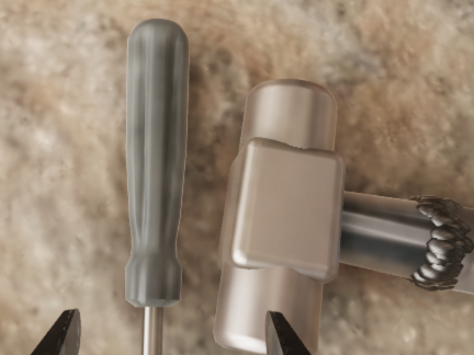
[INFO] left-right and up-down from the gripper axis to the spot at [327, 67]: 5.6cm right and 1.2cm up
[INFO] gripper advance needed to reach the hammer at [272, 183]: 5.5cm
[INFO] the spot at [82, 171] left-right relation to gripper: left
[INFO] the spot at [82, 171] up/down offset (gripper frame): 1.4cm down
